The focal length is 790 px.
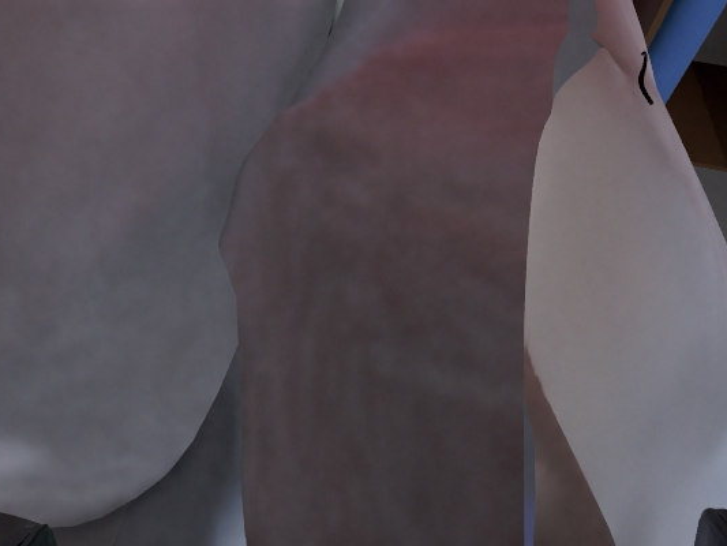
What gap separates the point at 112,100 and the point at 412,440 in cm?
16.4

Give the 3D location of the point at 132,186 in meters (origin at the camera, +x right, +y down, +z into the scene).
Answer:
(-0.065, -0.024, 0.224)

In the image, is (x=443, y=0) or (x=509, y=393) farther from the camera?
(x=443, y=0)

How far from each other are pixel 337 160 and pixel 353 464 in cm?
4.4

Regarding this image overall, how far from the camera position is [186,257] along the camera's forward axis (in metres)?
0.27

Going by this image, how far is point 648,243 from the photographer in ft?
0.47

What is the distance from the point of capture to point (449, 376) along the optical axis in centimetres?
7.5

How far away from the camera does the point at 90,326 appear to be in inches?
9.04

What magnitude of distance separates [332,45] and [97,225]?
7.53 inches

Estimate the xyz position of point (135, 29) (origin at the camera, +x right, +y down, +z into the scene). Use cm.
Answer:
(-6.2, -6.6, 21.5)

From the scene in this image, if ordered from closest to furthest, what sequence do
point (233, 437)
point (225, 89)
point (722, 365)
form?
point (722, 365) → point (225, 89) → point (233, 437)

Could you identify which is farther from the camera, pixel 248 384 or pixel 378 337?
pixel 248 384

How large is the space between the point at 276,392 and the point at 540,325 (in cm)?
4.1

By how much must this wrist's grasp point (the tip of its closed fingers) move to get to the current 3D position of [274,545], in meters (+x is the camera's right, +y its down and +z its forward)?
(-0.012, -0.002, 0.001)

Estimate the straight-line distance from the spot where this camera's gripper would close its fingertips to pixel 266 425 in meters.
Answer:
0.03

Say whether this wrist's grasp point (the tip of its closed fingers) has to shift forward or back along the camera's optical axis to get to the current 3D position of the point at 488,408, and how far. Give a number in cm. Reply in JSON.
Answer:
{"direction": "back", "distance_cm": 2.5}

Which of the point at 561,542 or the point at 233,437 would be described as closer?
the point at 561,542

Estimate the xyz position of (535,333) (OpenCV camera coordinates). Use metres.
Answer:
(0.021, 0.007, 0.096)

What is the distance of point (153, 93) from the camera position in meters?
0.23

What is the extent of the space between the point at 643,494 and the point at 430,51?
0.09 metres

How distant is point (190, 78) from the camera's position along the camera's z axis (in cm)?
24.0

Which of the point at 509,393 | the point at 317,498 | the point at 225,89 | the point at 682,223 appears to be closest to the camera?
the point at 509,393

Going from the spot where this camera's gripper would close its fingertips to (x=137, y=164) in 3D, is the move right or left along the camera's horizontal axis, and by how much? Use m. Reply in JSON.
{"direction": "left", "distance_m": 0.065}

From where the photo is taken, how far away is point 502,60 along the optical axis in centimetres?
12.3

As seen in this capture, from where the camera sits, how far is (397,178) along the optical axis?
0.314 ft

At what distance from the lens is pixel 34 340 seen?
207 millimetres

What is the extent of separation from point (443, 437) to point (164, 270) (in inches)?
7.95
